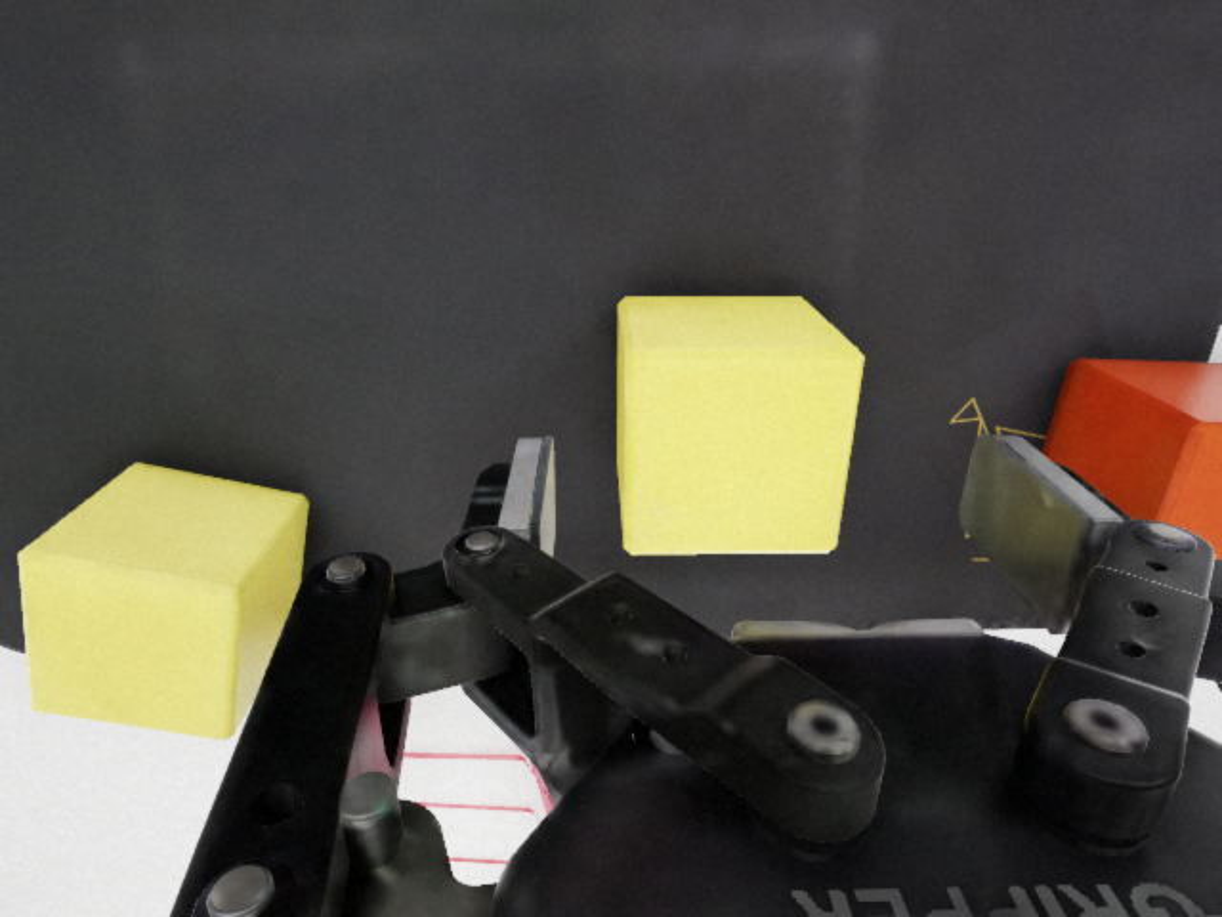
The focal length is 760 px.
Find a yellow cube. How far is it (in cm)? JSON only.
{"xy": [747, 383], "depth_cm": 15.7}
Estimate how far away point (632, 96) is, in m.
0.180
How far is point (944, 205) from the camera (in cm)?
19.2
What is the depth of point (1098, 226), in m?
0.195
